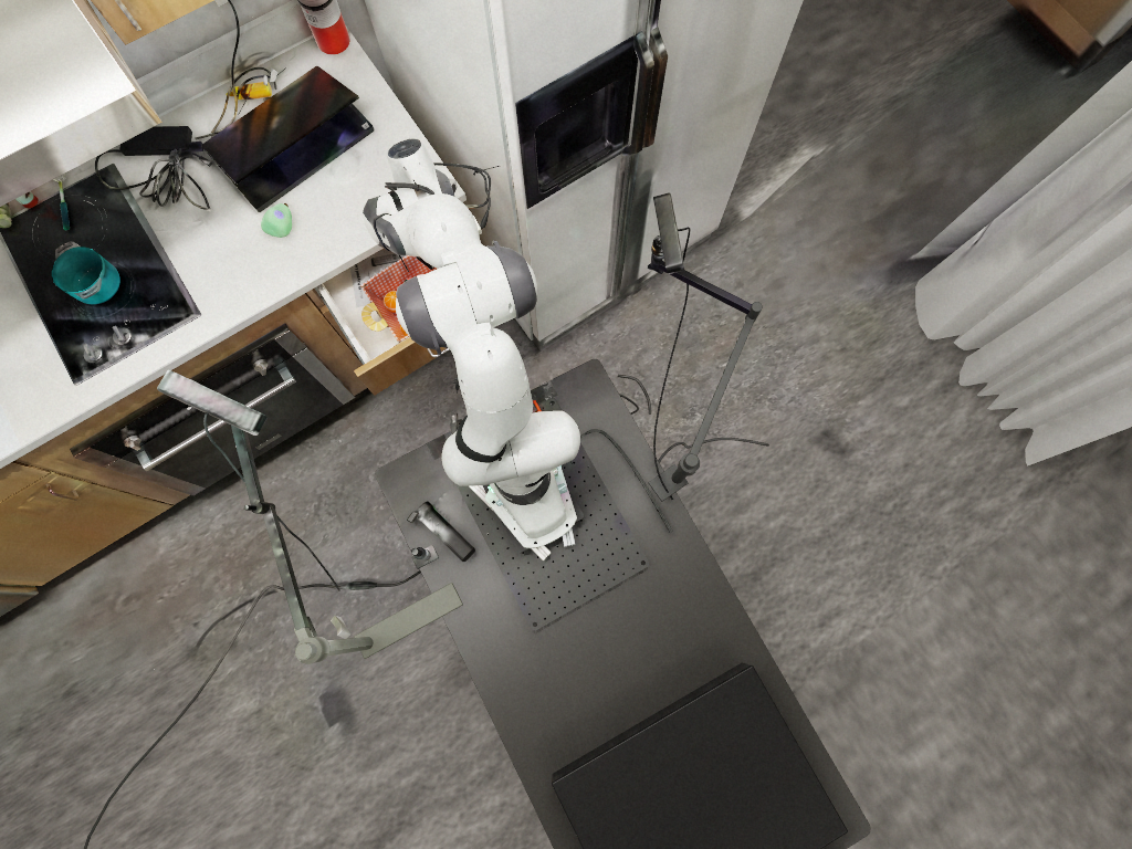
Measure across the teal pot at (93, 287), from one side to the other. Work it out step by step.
Actual size ~ 12.0 cm
Opposite edges: (71, 296), (97, 252)
Apparent size = sqrt((97 - 71)**2 + (296 - 252)**2) = 51 px
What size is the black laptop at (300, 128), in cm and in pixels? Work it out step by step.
Actual size ~ 35.5 cm
Opposite edges: (229, 179), (352, 91)
Apparent size = sqrt((352 - 229)**2 + (179 - 91)**2) = 151 px
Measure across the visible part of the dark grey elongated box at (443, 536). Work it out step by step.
Actual size ~ 16.3 cm
Opposite edges: (416, 509), (467, 560)
Apparent size = sqrt((467 - 416)**2 + (560 - 509)**2) = 72 px
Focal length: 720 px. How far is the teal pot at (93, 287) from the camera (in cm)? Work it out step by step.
Depth = focal length * actual size / apparent size = 720 * 12.0 / 51 = 169.4 cm
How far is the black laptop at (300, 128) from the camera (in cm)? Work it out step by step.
Depth = focal length * actual size / apparent size = 720 * 35.5 / 151 = 169.3 cm
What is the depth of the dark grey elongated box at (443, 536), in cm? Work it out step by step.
Depth = focal length * actual size / apparent size = 720 * 16.3 / 72 = 163.0 cm
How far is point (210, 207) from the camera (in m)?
1.76
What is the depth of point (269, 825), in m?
2.21
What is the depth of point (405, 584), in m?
2.39
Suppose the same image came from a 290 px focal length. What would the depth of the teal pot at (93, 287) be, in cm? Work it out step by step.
Depth = focal length * actual size / apparent size = 290 * 12.0 / 51 = 68.2 cm
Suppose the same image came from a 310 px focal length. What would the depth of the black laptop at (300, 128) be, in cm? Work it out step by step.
Depth = focal length * actual size / apparent size = 310 * 35.5 / 151 = 72.9 cm
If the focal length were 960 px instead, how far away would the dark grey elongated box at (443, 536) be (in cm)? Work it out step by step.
Depth = focal length * actual size / apparent size = 960 * 16.3 / 72 = 217.3 cm
